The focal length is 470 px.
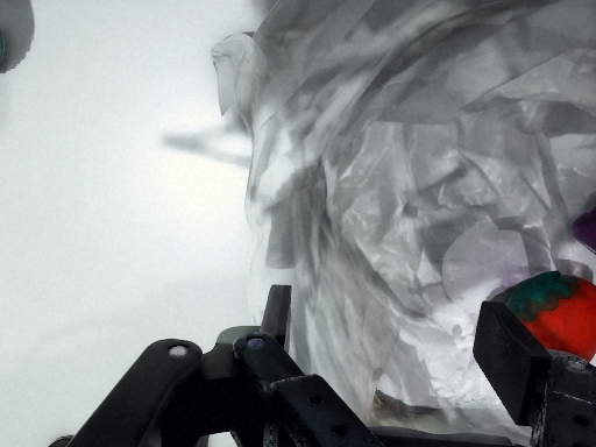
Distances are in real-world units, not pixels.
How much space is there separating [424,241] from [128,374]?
0.178 metres

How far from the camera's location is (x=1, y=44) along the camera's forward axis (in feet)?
0.731

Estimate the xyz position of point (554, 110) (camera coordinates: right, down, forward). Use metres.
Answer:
(0.122, -0.054, 0.222)

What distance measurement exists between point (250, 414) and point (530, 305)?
156 millimetres

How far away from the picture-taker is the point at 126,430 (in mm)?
85

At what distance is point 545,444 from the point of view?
0.276 feet

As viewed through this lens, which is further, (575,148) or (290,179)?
(575,148)

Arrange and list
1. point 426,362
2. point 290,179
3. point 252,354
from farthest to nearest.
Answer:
point 426,362, point 290,179, point 252,354

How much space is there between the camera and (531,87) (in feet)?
0.718

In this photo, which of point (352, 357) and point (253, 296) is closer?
point (253, 296)

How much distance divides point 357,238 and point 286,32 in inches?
4.17

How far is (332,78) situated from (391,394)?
0.180 metres

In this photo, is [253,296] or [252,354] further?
[253,296]

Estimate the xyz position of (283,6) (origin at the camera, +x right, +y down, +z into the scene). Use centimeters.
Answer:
(-0.6, -9.3, 20.0)

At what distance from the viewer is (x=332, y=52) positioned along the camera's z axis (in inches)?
7.71

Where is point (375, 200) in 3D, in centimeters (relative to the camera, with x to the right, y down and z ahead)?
(3.9, -1.2, 23.8)

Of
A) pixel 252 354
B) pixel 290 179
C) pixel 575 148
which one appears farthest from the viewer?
pixel 575 148

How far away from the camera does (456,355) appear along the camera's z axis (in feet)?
0.861

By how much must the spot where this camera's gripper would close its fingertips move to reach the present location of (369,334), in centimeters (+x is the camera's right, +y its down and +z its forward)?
(0.8, 2.8, 7.9)

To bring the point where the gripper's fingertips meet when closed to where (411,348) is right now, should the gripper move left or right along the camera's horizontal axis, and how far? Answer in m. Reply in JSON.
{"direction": "right", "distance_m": 0.034}

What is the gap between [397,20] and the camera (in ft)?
0.624

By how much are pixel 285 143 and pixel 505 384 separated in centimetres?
12.2

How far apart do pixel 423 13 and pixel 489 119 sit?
67 mm

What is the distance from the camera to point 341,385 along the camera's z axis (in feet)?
0.763

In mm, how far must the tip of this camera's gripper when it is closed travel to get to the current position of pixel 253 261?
65

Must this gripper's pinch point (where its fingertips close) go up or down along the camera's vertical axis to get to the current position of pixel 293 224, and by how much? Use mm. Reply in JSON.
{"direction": "up", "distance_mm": 31}

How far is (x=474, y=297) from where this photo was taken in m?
0.252
